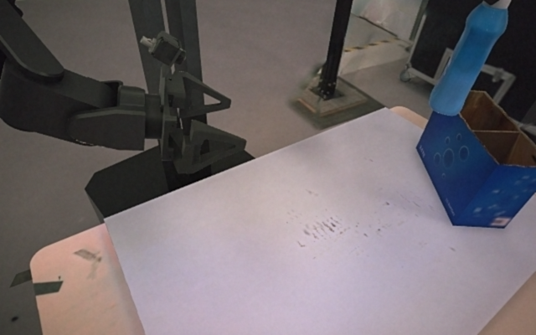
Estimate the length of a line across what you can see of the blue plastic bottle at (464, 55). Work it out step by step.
Physical size ≈ 5.0 cm
Edges: (453, 50), (483, 65)
Apparent size = √((483 - 453)² + (65 - 50)²) = 34 px
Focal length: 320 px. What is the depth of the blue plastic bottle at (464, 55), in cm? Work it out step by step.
Distance from the camera = focal length × physical size / apparent size = 320 × 5.0 / 34 = 47.1 cm
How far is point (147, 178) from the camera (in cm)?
124.1
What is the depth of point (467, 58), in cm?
48.8
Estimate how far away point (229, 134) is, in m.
0.392
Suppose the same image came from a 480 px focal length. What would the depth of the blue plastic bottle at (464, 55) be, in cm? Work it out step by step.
Distance from the camera = focal length × physical size / apparent size = 480 × 5.0 / 34 = 70.6 cm
